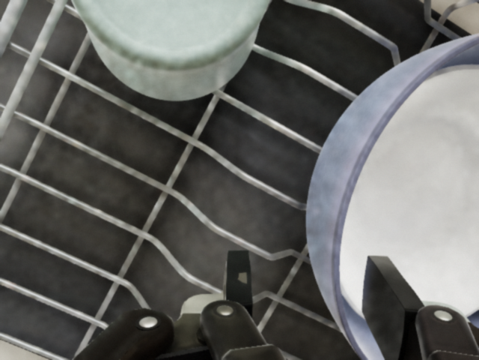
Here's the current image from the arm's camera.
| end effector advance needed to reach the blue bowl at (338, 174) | 2.9 centimeters |
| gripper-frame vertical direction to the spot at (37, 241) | Down |
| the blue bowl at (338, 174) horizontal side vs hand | Right |
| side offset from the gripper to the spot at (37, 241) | Left 13.2 centimeters |
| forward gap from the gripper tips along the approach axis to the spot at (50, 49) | 13.9 centimeters |
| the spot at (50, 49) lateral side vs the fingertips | Left |
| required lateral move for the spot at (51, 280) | Left |
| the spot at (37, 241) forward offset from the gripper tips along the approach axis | 10.2 centimeters |
